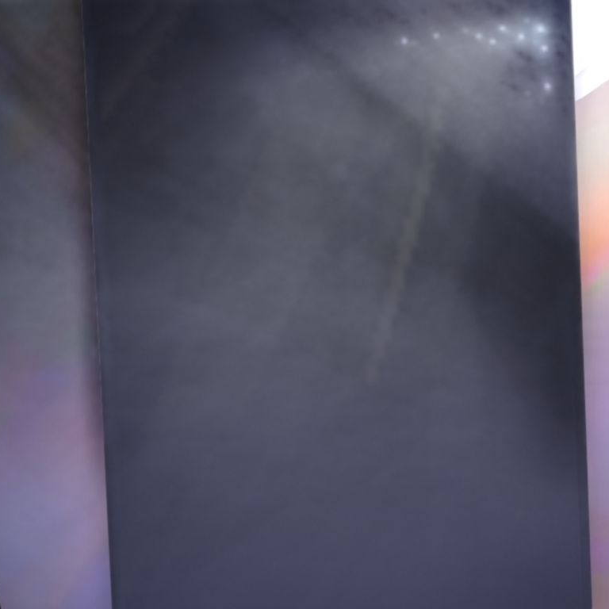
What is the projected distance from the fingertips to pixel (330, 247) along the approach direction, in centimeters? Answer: 3.2 centimeters.
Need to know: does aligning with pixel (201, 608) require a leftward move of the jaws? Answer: Yes.
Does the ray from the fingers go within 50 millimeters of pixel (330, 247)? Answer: Yes.
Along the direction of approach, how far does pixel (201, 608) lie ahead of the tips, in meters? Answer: 0.005 meters.
